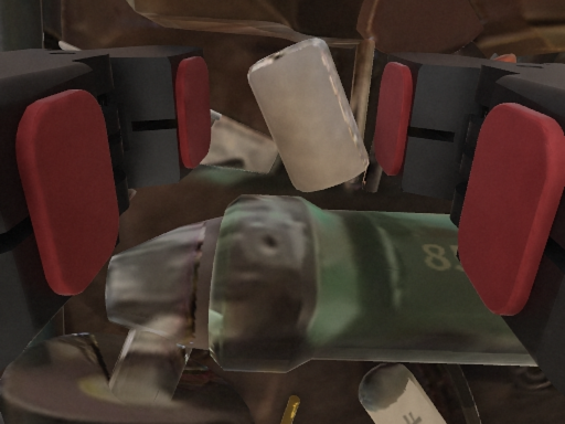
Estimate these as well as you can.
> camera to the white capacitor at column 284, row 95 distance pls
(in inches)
Estimated at 5.8 inches.
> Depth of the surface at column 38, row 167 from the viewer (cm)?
6.2 centimetres from the camera.
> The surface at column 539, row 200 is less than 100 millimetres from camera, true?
Yes.
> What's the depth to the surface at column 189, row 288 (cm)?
Close to 14.1 centimetres.
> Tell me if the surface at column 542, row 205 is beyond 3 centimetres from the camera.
Yes.
